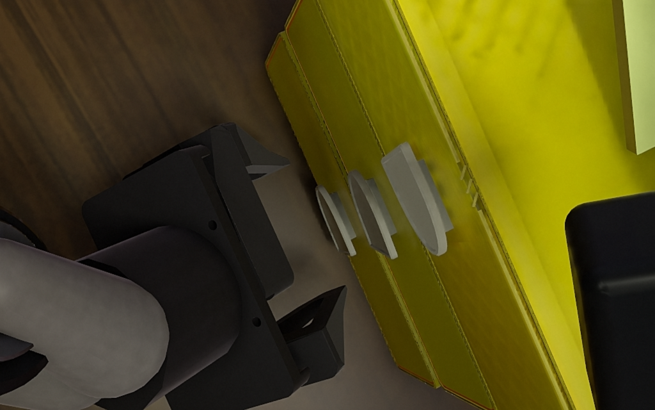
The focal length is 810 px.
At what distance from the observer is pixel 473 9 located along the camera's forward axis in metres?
0.249

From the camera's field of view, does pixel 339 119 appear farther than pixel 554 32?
Yes

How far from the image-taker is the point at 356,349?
18.02 inches

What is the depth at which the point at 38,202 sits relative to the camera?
43.1 centimetres

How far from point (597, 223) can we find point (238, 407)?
0.218 meters

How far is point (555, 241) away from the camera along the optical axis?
249 mm

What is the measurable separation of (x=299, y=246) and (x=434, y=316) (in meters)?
0.127

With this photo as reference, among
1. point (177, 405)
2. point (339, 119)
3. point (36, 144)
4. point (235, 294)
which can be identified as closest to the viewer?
point (235, 294)

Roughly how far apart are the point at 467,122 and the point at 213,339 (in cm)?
12.2

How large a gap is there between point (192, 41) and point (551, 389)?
287 mm

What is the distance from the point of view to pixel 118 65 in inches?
17.42

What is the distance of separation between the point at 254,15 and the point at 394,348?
0.663 ft

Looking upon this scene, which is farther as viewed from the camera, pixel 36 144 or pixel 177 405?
pixel 36 144

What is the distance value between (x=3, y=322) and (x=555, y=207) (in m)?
0.163

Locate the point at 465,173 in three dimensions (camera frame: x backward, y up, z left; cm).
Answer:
(-24.7, 0.9, -4.2)

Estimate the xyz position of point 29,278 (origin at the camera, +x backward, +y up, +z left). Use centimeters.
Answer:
(-21.5, -1.9, 7.9)

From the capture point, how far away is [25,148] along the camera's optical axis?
16.98 inches

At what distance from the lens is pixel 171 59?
0.448 metres

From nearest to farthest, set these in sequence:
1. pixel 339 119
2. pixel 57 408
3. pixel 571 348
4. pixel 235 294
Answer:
pixel 571 348 < pixel 57 408 < pixel 235 294 < pixel 339 119

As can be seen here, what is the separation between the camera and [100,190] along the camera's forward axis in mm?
437

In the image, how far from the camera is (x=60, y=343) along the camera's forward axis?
9.05 inches

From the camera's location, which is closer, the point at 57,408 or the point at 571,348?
the point at 571,348

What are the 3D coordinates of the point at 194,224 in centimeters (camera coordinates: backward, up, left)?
(-30.9, -0.7, 5.1)
